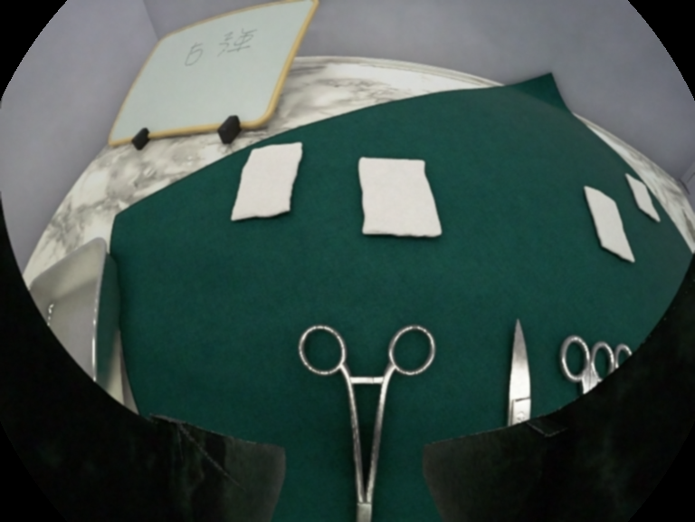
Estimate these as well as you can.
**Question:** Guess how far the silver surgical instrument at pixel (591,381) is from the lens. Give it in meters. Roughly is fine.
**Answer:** Around 0.10 meters

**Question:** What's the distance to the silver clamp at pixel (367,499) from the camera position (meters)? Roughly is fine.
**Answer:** Around 0.08 meters

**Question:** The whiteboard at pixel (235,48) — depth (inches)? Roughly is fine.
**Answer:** Around 9 inches

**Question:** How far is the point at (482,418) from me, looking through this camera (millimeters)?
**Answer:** Around 105 millimeters

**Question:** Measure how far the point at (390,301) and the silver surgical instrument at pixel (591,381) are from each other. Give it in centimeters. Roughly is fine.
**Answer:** Around 14 centimeters

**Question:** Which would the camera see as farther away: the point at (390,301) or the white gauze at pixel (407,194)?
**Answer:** The white gauze at pixel (407,194)

